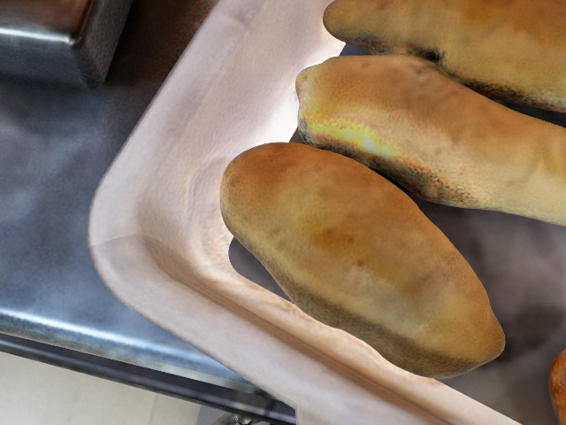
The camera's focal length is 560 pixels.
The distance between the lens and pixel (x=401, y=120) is 0.251 m.
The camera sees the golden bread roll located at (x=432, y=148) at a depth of 0.247 m.
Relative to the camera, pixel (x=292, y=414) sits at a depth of 0.351 m.
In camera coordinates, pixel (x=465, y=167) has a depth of 0.245 m.
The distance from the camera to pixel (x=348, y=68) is 0.264 m.
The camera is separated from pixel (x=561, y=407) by 0.221 m.
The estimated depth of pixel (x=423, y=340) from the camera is 0.217 m.
